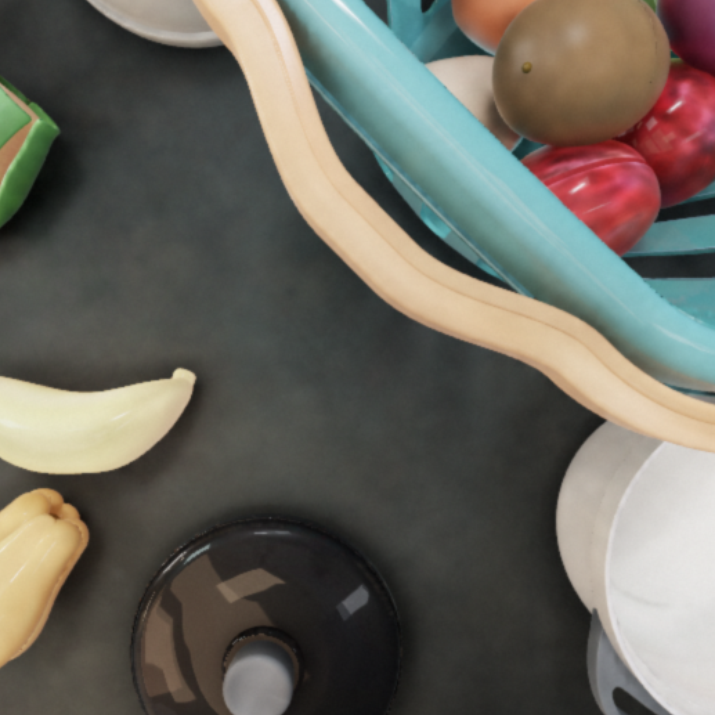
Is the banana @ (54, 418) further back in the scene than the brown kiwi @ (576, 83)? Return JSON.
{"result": true}
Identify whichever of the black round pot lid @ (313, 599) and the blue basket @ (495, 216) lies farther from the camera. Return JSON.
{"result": "black round pot lid"}
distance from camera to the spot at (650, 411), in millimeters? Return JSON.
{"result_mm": 93}
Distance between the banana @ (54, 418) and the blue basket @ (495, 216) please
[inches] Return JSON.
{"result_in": 6.7}
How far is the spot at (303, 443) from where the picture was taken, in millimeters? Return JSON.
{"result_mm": 216}
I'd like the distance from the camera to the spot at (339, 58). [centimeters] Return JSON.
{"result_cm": 8.9}
